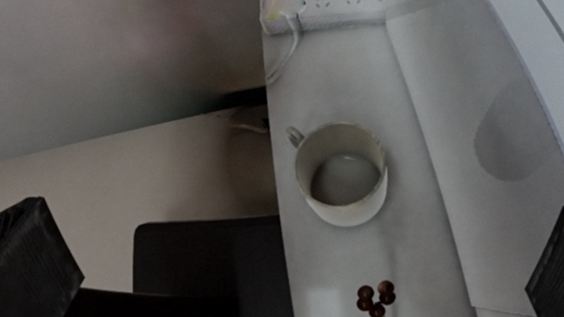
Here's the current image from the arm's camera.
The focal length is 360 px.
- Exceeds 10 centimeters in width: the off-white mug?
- nope
